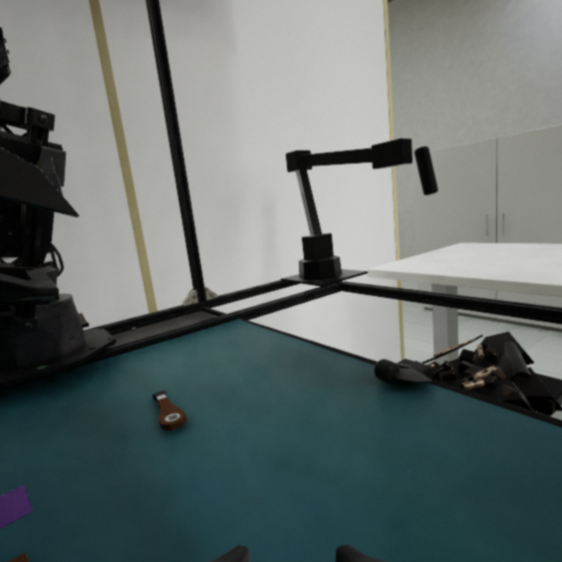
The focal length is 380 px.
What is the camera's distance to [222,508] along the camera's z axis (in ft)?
0.883

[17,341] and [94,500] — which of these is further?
[17,341]

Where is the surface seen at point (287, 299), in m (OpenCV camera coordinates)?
(0.014, 0.038, 0.798)

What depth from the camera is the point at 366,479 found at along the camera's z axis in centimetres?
28.0

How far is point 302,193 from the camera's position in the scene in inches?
39.20

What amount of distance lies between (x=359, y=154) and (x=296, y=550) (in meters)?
0.786

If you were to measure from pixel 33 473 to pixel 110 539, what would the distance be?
0.427 feet

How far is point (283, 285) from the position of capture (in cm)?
100.0

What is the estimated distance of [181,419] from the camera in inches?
15.04

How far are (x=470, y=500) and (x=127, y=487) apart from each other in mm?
254

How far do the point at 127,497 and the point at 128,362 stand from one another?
0.310 m

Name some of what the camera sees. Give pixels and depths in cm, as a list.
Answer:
- foreleg [177, 417]: 38.7 cm

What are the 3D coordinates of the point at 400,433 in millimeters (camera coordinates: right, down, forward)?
(104, 133, 329)

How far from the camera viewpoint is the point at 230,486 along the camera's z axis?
290 mm

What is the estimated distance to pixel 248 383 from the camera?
461 mm

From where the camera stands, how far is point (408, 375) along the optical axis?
408 millimetres

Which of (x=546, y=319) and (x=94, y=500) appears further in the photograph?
(x=546, y=319)

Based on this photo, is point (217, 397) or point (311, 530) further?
point (217, 397)
